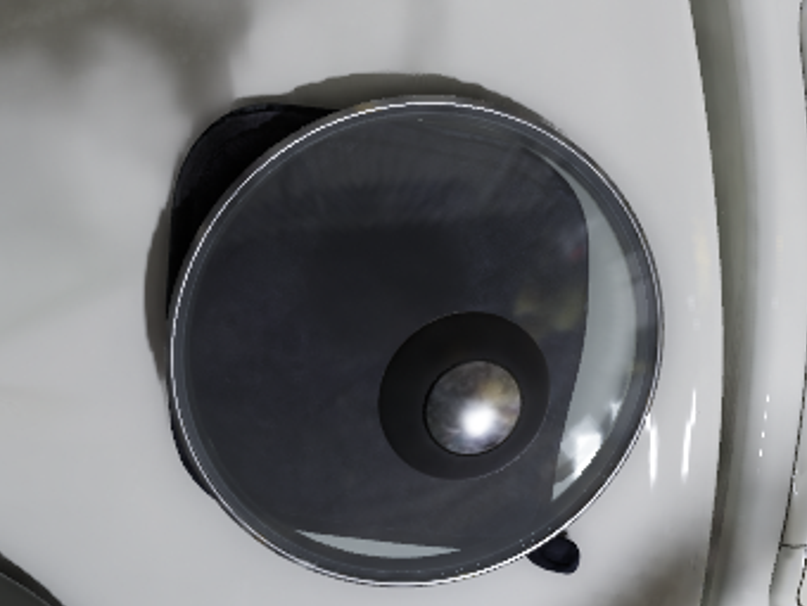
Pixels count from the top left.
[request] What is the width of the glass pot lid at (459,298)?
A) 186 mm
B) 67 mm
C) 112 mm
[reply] A
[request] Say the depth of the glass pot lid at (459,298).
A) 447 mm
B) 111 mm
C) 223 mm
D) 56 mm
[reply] C
